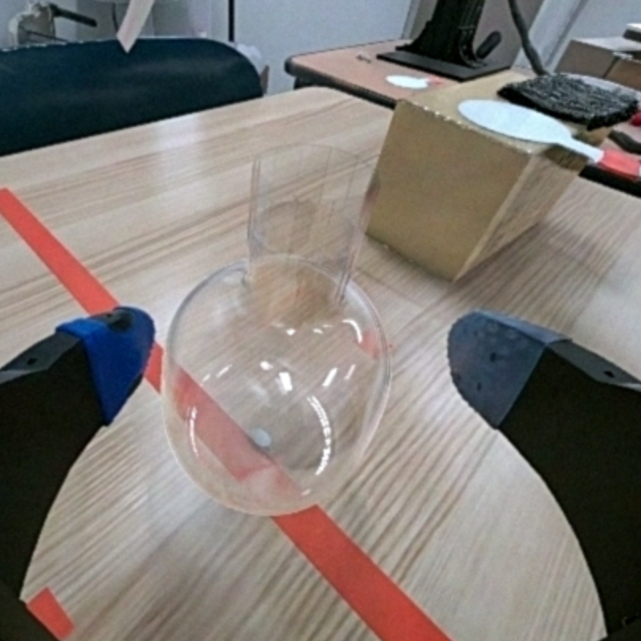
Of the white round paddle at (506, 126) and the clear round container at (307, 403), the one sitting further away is the white round paddle.
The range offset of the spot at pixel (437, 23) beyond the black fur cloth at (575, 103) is 0.495 m.
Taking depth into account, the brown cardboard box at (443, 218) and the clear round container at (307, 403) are 0.228 m apart.
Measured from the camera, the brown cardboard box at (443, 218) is 0.299 m away.
